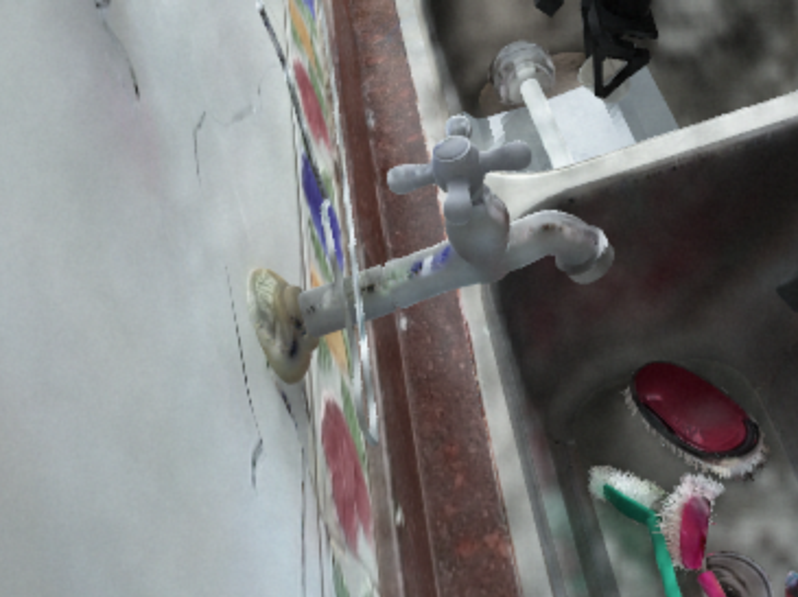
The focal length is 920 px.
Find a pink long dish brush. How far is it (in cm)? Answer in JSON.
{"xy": [685, 554], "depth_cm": 74.2}
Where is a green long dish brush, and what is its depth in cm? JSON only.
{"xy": [648, 504], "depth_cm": 77.9}
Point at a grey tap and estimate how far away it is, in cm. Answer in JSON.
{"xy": [462, 259], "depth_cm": 42.6}
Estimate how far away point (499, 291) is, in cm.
73.8
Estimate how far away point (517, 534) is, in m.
0.57
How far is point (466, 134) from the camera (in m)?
0.41
